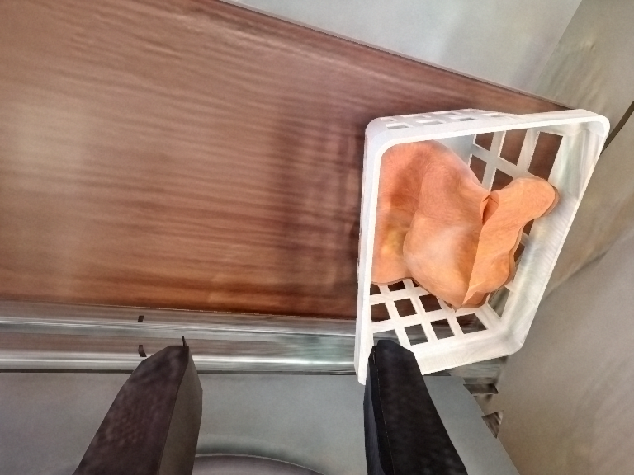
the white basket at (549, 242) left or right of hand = Right
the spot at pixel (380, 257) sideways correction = Right: 4.6 cm
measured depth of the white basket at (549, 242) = 22.6 cm
